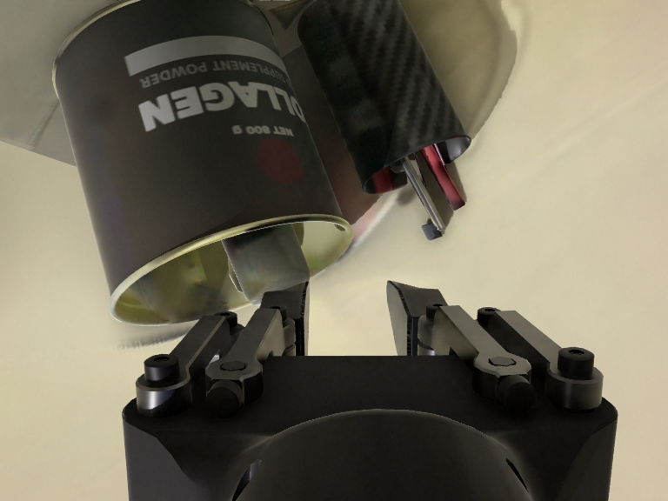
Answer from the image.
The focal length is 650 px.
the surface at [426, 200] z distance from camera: 385 mm
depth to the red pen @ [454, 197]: 389 mm
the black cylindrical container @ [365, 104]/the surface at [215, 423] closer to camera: The surface at [215, 423]
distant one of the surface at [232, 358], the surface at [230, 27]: The surface at [230, 27]
